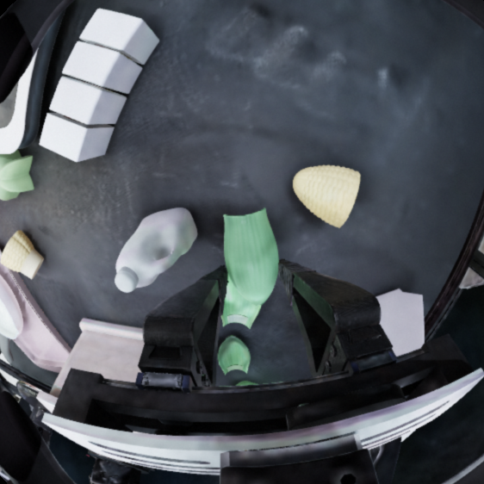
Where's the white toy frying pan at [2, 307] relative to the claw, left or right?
Left.
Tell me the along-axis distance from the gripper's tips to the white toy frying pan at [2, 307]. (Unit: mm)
About 12 mm.
